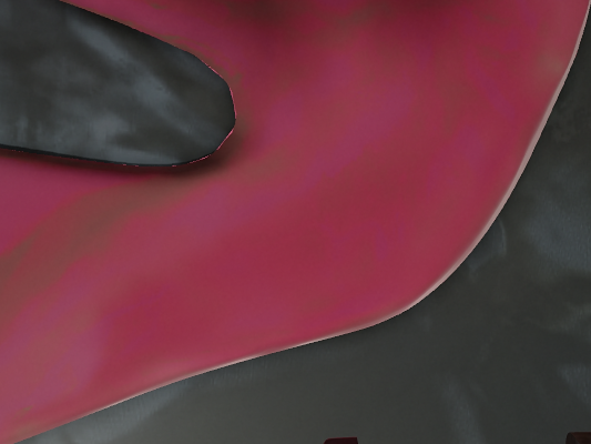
The camera sees point (163, 40) at a depth of 347 mm.
Point (424, 70) is at a depth of 389 mm.
Point (171, 262) and point (121, 0) sit about 117 mm from each other.
